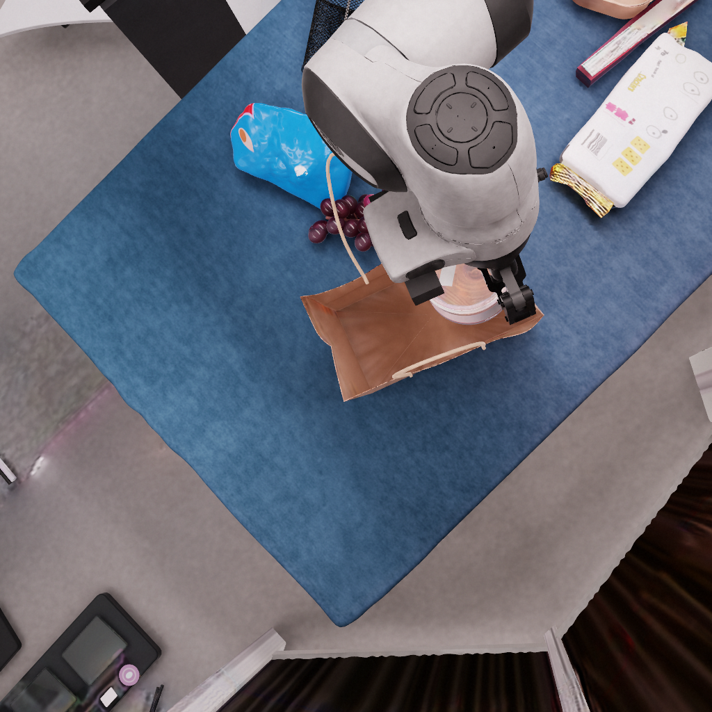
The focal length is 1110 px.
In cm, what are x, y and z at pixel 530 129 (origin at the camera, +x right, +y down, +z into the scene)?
(11.2, -14.5, 71.5)

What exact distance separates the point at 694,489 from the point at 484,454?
1.769ft

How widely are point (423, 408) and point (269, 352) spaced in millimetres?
195

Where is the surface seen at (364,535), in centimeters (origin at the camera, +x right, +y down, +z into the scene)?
(1.0, 21.0, 129.9)

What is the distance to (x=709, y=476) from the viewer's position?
165.5cm

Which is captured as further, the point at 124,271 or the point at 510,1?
the point at 124,271

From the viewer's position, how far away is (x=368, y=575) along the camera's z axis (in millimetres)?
1294

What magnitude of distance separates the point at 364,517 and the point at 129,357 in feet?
1.132

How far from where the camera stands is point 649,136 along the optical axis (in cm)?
125.1

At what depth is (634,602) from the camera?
1520mm

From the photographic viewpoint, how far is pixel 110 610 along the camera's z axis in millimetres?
2031

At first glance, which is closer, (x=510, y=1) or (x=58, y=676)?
(x=510, y=1)

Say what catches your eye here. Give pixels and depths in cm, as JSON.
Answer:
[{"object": "black mesh pen holder", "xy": [347, 10], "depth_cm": 126.8}]

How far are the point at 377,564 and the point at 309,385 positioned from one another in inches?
8.86

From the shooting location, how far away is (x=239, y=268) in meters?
1.344

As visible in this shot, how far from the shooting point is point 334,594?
1297 mm

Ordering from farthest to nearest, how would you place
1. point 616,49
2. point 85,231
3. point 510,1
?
point 85,231 > point 616,49 > point 510,1

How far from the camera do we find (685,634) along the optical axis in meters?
1.166
